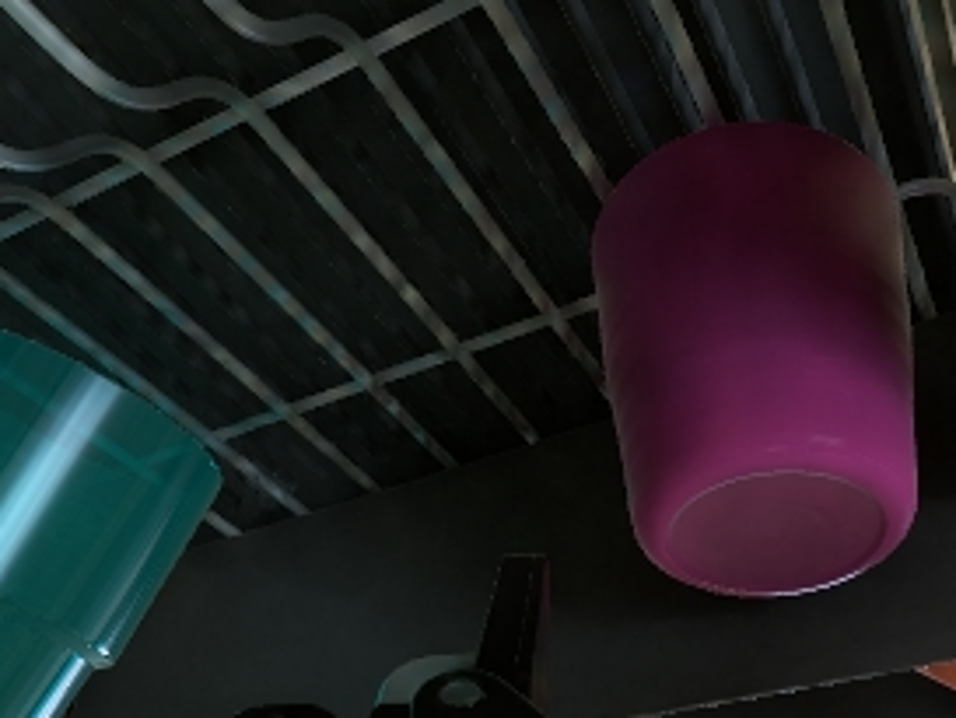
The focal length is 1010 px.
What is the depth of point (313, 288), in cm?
28.7
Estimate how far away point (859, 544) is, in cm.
20.7
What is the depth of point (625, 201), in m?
0.229
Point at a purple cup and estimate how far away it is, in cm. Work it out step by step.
Location: (730, 274)
Endpoints: (732, 122), (785, 595)
Span in the image = sqrt((785 - 732)**2 + (595 - 122)**2) = 476 px
Real span ~ 10.3 cm
Distance = focal length * real span / span in the image = 1010 * 10.3 / 476 = 21.9 cm
